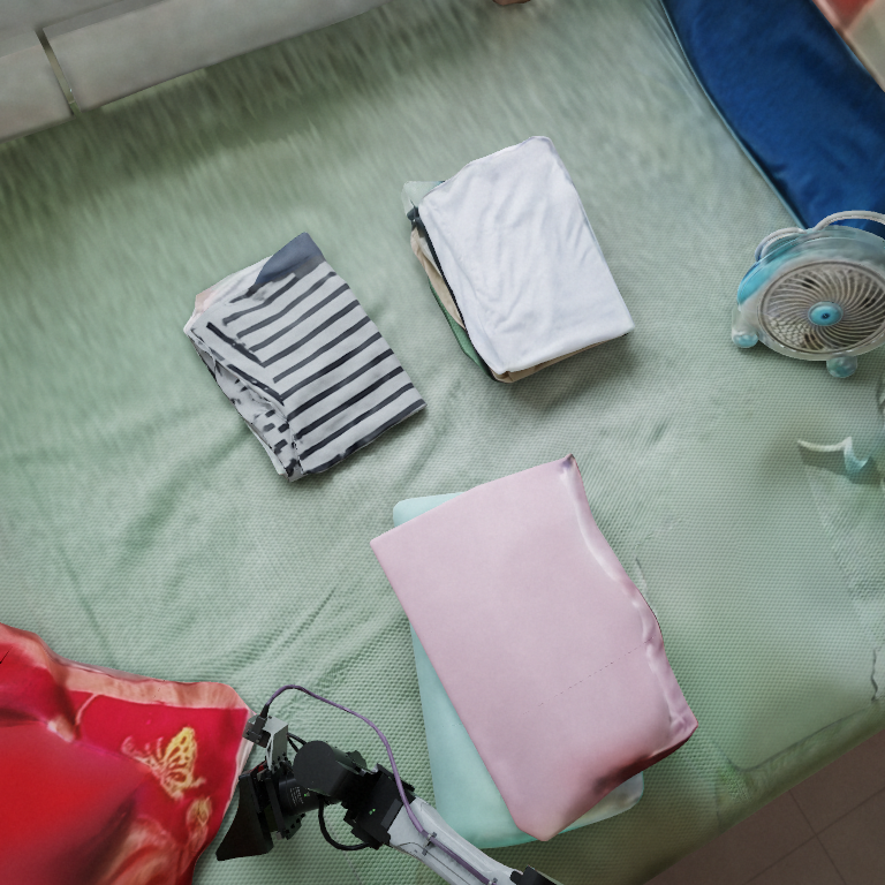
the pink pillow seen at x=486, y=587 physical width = 30 centimetres
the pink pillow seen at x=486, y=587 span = 44 centimetres
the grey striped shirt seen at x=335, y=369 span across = 26 centimetres
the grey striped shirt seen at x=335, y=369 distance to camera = 138 centimetres
